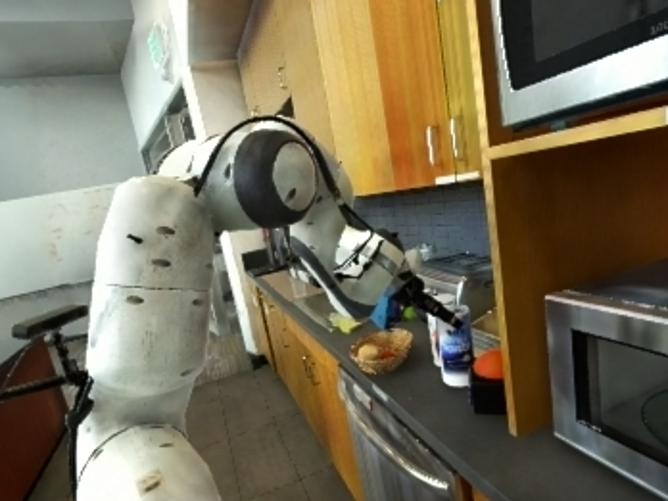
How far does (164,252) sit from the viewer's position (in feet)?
1.105

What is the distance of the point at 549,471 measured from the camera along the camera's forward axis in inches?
24.82

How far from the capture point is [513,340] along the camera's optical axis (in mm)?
698

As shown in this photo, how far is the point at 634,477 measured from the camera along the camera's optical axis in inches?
22.24

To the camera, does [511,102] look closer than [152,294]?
No

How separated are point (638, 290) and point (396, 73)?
0.836m

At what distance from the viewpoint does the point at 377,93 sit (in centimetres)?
128.9

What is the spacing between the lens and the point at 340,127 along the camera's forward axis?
159.7cm

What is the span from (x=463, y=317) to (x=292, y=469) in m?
1.556

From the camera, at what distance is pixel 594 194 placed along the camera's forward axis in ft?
2.427

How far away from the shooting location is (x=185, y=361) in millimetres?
347

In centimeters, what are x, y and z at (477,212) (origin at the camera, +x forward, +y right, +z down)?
(142.1, 48.9, -12.2)

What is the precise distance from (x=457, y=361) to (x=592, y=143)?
19.85 inches

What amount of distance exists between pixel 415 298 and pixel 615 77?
0.516m

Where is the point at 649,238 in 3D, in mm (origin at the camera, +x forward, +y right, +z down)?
(802, 606, -15)

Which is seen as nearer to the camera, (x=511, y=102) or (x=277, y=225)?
(x=277, y=225)

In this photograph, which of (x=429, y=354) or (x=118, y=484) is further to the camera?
(x=429, y=354)
